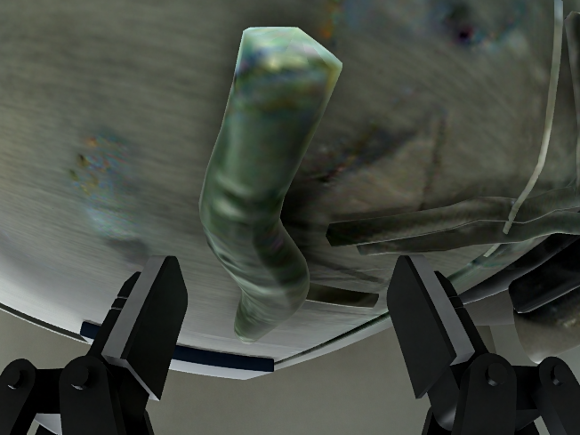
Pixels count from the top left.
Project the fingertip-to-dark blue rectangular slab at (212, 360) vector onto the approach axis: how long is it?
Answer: approx. 62 mm
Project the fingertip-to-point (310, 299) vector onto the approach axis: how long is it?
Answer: approx. 6 mm
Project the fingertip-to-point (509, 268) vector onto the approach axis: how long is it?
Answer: approx. 55 mm
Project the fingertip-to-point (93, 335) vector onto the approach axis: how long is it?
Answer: approx. 48 mm
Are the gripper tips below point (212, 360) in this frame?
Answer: no
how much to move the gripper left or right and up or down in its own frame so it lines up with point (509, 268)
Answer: right: 162 mm; down: 56 mm
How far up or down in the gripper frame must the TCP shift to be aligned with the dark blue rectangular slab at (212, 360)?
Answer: down: 165 mm
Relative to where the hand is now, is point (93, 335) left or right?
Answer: left
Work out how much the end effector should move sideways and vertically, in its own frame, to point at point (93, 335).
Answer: left: 162 mm; down: 126 mm
